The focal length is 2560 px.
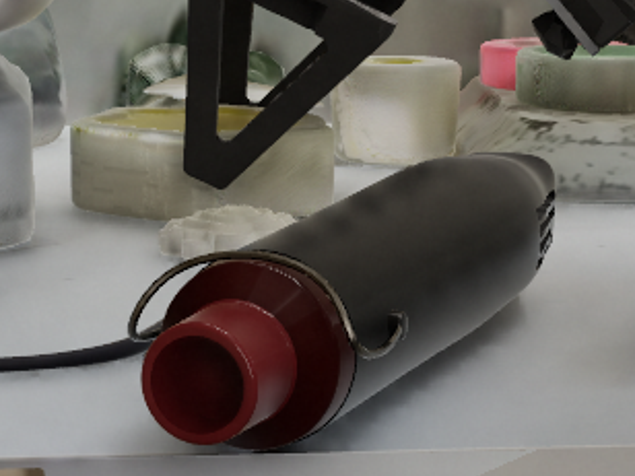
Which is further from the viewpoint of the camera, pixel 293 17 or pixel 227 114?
pixel 227 114

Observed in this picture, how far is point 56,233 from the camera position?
2.653ft

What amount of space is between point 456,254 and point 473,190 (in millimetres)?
38

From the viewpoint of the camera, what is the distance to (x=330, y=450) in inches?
20.97

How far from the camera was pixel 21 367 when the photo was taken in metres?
0.601

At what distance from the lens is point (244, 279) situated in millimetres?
517

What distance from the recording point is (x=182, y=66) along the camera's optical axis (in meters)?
1.075

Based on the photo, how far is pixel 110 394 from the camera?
583 mm

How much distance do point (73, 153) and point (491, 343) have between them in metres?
0.250

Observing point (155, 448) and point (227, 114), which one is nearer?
point (155, 448)

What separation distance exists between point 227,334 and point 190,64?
0.314m

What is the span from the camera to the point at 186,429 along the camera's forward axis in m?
0.501

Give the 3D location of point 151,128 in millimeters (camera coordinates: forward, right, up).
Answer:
(836, -54, 36)

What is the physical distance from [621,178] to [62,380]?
32.8cm

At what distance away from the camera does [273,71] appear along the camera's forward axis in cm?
108.5

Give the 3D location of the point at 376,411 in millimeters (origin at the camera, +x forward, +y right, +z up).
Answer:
(568, 13, -38)
